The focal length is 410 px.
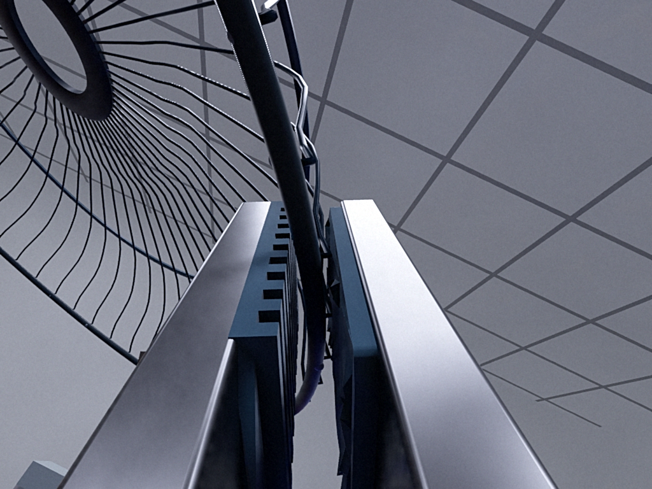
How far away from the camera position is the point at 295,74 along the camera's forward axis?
6.6 centimetres

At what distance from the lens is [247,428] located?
0.033m

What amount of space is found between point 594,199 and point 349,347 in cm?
195.5

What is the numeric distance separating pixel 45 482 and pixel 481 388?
46.9cm

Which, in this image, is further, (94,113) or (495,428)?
(94,113)

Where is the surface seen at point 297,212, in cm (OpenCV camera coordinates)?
(-0.3, -0.4, 4.5)

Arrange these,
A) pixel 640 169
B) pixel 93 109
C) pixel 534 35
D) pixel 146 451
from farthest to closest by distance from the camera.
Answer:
pixel 640 169
pixel 534 35
pixel 93 109
pixel 146 451

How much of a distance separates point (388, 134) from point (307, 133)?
5.863ft

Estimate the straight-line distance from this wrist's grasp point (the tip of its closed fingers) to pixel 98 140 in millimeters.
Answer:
138

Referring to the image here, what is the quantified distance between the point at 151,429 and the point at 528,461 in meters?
0.022

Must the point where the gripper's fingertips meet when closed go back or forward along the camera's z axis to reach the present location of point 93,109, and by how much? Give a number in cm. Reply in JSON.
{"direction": "forward", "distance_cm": 7.3}

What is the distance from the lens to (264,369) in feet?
0.113

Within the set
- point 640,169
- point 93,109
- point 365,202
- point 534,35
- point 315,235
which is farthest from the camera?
point 640,169

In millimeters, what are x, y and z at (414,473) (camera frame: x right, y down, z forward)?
(5, 12, 22)

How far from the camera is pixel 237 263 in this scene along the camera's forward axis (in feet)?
0.153

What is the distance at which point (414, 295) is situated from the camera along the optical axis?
0.039m

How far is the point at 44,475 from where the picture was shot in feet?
1.193

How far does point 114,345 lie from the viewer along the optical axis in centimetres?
21.2

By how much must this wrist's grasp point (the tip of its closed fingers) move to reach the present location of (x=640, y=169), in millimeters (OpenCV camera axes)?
(1144, -275, 1401)

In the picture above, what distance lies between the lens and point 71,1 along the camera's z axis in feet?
0.385

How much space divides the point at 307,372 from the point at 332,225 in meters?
0.030

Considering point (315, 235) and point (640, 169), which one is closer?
point (315, 235)

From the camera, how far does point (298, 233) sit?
4.8cm

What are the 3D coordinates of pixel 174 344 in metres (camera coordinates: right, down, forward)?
(-0.012, 0.008, 0.032)

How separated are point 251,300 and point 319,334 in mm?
27

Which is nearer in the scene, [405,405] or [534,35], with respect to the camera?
[405,405]

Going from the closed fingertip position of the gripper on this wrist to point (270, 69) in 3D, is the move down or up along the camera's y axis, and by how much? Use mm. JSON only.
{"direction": "up", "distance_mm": 19}
